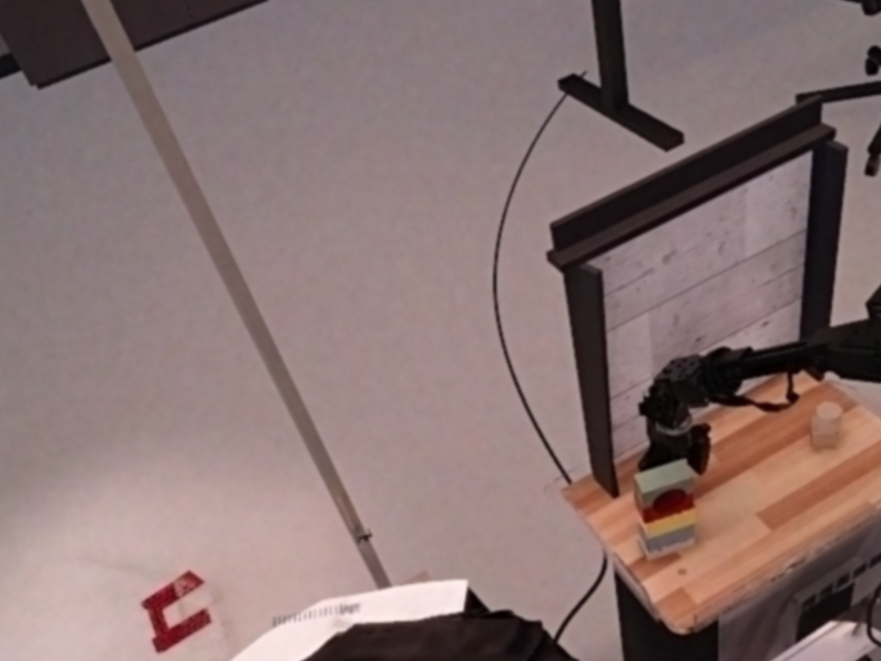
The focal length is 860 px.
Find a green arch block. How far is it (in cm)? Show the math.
Position in the image: (659, 477)
Edges: (636, 493), (692, 474)
Apparent size = √((692 - 636)² + (493 - 474)²) = 59 px
Actual size ≈ 6.5 cm
Distance = focal length · actual size / apparent size = 860 · 6.5 / 59 = 94.7 cm
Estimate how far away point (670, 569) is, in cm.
101.4
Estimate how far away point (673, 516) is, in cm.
98.0
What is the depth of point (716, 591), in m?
0.982
